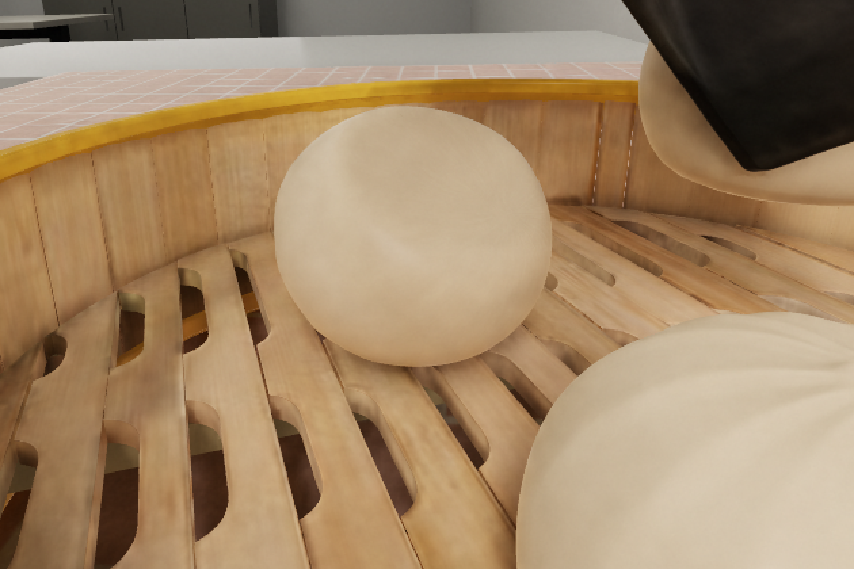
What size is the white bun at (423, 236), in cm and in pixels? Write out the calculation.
True span ≈ 4.8 cm
Edges: (273, 236), (551, 236)
Span in the image = 551 − 273 = 278 px
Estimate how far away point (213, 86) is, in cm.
66.0
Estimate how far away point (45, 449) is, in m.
0.104
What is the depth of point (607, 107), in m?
0.193
